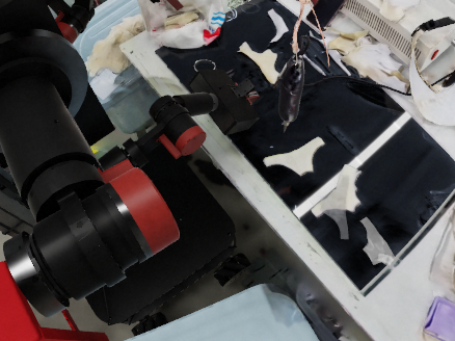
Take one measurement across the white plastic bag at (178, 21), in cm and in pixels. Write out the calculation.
Physical span ≈ 21.5 cm
Endpoints: (149, 25), (225, 15)
Span in pixels = √((225 − 149)² + (25 − 15)²) = 77 px
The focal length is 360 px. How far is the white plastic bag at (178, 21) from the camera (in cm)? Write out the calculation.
Depth = focal length × physical span ÷ span in pixels = 360 × 21.5 ÷ 77 = 100.5 cm
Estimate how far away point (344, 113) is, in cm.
84.6
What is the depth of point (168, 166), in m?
1.339
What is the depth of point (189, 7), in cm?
99.9
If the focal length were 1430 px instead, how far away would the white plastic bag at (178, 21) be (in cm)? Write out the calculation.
Depth = focal length × physical span ÷ span in pixels = 1430 × 21.5 ÷ 77 = 399.3 cm
